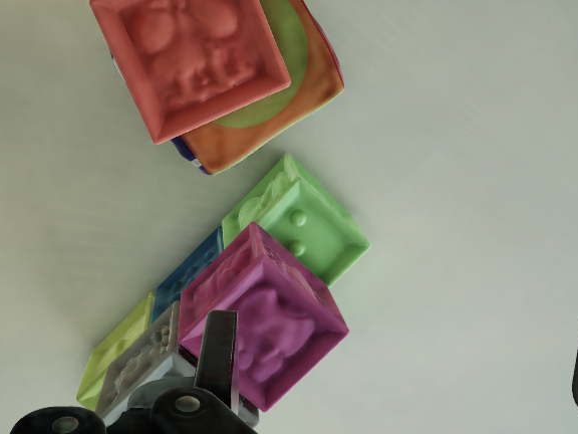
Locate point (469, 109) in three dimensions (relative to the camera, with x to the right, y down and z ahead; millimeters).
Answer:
(101, -60, 401)

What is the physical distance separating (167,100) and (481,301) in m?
0.26

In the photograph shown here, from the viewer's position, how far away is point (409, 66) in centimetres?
39.1

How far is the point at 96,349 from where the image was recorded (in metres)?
0.41

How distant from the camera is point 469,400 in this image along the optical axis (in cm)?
45.4

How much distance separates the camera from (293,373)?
0.31 m

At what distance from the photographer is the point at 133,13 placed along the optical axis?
24.4 centimetres

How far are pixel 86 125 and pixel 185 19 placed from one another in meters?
0.15

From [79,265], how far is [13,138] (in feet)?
0.26

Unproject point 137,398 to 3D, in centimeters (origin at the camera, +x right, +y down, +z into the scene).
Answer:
(-2.7, 3.2, 12.5)

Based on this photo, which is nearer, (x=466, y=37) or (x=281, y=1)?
(x=281, y=1)

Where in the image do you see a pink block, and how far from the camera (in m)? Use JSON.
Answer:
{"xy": [300, 311], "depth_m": 0.308}

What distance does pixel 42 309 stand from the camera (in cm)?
40.6

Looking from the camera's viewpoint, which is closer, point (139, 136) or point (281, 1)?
point (281, 1)

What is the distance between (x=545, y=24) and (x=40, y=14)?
0.888 feet

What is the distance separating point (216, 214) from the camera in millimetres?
402

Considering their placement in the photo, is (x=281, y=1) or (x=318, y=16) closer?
(x=281, y=1)

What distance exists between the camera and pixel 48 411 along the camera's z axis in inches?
4.38
